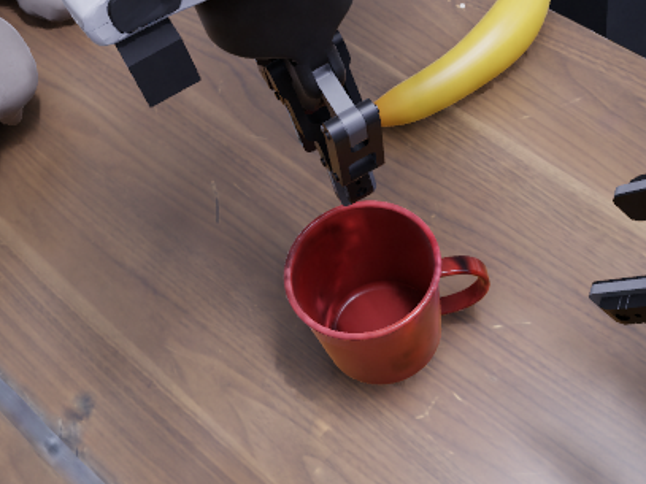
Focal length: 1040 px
How far from the camera would you say the yellow banana near <418, 99> is? Reply in plain English.
The camera sees the yellow banana near <418, 99> at a depth of 0.730 m.
Tell me how far into the scene pixel <134, 273> sits, measured from the camera. Reply in plain English.
In camera coordinates, pixel <134, 273> has a depth of 0.736 m.
how far is the red cup near <392, 310> from the yellow banana near <418, 99> in real life
Reply in plain English.
The straight-line distance between the yellow banana near <418, 99> and the red cup near <392, 310> is 0.155 m.
Estimate how far from the lens pixel <48, 367> is. Reply in plain English.
From the lens, pixel <48, 367> is about 0.710 m away.
Is distance camera to the red cup near <392, 310> smaller than 0.3 m? (yes/no)
no
How far from pixel <184, 211> is pixel <134, 273>? Reply in plain English.
Measured point to point, pixel <134, 273> and pixel <184, 211> are 0.059 m apart.
Pixel <522, 329> is less than 2 m from camera, true? (yes/no)
yes
